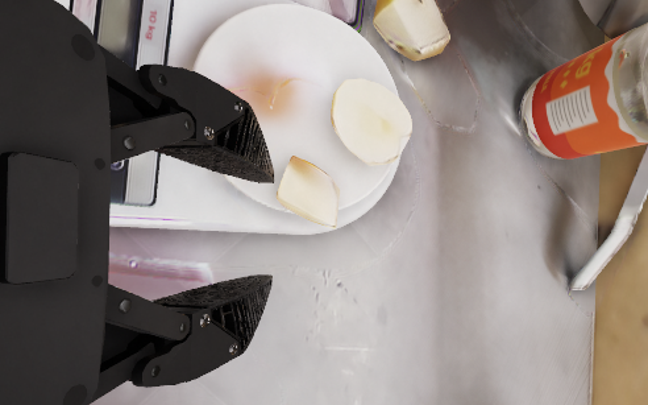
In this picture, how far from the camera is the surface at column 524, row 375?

33.0 cm

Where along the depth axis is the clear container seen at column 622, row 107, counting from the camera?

24.3 cm

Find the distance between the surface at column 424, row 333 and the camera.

31.2 cm

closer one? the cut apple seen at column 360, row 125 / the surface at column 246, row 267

the cut apple seen at column 360, row 125

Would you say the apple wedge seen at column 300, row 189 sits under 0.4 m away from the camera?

yep

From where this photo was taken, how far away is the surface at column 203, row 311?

13.4 cm

